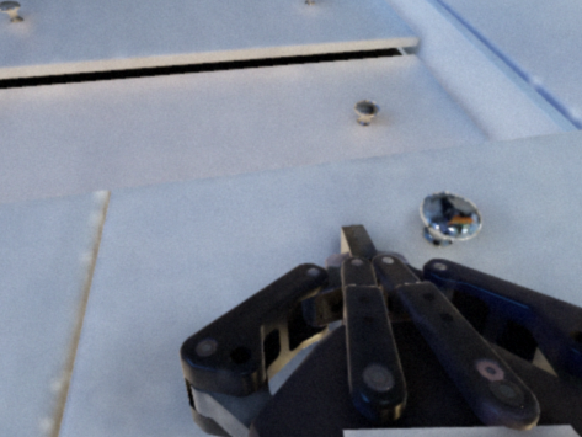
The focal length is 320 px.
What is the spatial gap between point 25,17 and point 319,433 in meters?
0.722

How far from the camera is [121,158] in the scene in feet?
1.164

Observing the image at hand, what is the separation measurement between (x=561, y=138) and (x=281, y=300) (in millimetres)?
262

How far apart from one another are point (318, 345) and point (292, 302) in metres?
0.018

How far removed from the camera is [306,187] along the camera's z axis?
20.5cm

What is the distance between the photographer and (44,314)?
0.157 metres

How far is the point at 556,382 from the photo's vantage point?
0.074m

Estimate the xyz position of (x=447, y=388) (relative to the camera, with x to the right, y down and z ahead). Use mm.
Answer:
(37, 39, 73)

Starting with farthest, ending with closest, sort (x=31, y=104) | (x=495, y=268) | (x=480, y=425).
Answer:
(x=31, y=104) → (x=495, y=268) → (x=480, y=425)

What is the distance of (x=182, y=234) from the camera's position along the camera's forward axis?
184 mm

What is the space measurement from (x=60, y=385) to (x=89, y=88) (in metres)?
0.429

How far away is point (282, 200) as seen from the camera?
19.9cm

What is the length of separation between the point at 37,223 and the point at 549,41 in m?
0.562

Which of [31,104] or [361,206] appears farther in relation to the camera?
[31,104]

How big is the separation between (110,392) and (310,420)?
0.359 feet

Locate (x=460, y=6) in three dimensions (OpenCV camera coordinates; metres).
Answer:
(0.249, -0.308, 0.447)

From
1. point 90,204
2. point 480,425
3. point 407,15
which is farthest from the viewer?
point 407,15

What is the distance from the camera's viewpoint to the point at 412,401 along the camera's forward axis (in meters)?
0.071

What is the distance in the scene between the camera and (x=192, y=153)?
0.359 metres

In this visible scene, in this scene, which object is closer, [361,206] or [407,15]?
[361,206]

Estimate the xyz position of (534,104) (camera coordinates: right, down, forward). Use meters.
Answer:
(0.252, -0.118, 0.317)

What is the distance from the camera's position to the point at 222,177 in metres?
0.211

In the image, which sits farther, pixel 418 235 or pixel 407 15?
pixel 407 15
